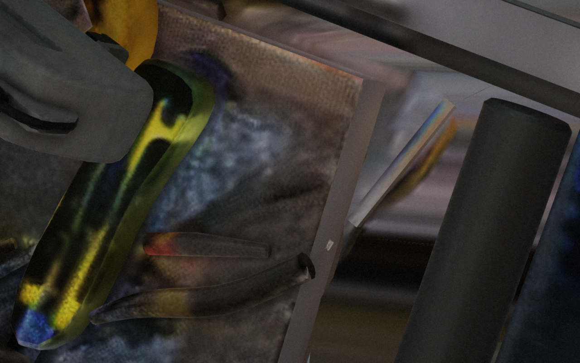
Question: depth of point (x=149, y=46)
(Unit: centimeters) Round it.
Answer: 97

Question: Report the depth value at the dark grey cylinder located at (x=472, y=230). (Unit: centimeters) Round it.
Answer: 80

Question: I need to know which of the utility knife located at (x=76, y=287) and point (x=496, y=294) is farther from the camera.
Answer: utility knife located at (x=76, y=287)

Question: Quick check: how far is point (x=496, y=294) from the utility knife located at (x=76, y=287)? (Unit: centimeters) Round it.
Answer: 25

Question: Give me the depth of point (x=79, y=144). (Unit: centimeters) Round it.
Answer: 86

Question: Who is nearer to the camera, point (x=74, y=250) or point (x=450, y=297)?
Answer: point (x=450, y=297)

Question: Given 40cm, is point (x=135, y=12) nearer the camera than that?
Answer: nope

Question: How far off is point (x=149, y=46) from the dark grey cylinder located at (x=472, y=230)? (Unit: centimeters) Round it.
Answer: 23

